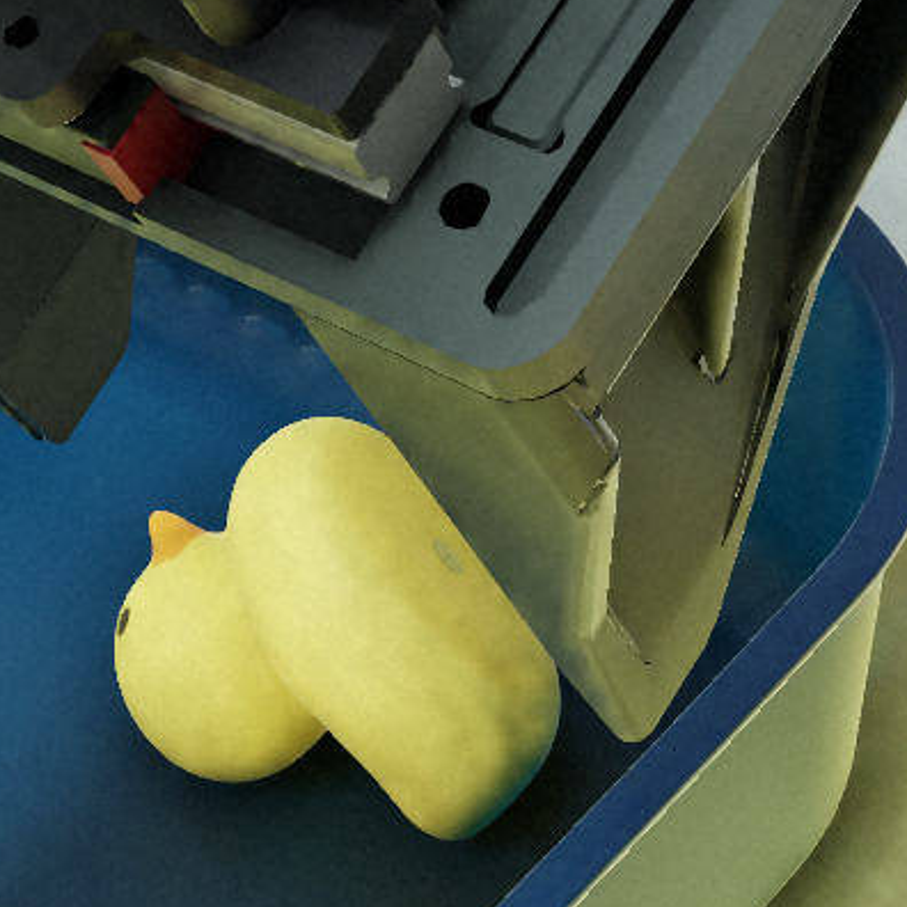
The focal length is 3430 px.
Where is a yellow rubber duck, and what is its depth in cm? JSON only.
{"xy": [227, 656], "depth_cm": 38.4}
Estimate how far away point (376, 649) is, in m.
0.369
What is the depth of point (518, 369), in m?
0.201
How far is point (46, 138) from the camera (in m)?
0.217
